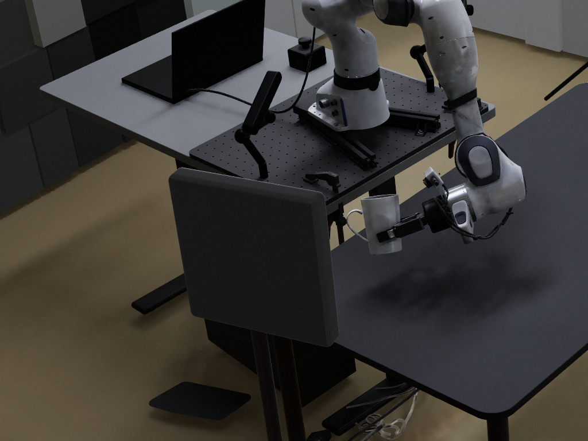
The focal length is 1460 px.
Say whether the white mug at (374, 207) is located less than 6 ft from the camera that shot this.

No

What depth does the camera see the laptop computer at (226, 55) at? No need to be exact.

14 ft

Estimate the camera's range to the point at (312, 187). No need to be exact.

12 ft

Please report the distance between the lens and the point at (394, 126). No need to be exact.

13 ft

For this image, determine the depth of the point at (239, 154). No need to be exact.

12 ft

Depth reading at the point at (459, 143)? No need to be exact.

11 ft

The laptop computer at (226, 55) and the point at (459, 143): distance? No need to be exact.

4 ft

